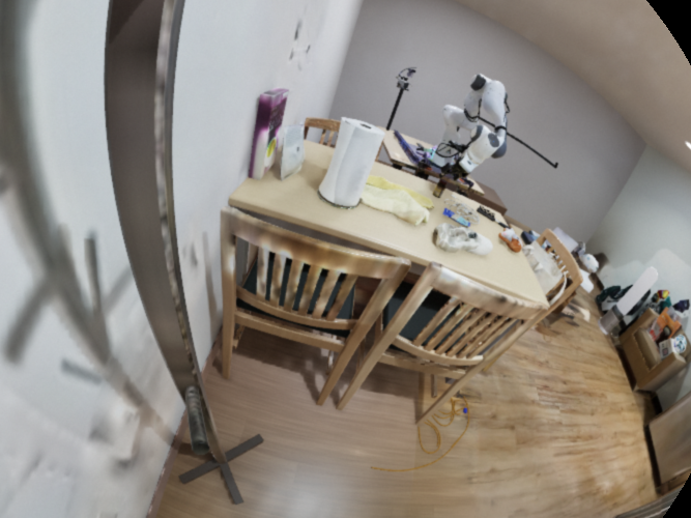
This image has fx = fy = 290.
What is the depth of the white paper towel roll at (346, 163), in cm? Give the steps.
Actual span: about 13.4 cm
Edges: (331, 158), (369, 171)
Span in pixels = sqrt((369 - 331)^2 + (171 - 158)^2) = 40 px
Distance = focal length * actual span / span in pixels = 290 * 13.4 / 40 = 97.2 cm
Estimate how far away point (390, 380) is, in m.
1.41
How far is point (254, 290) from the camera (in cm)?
102.2
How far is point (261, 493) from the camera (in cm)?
88.2
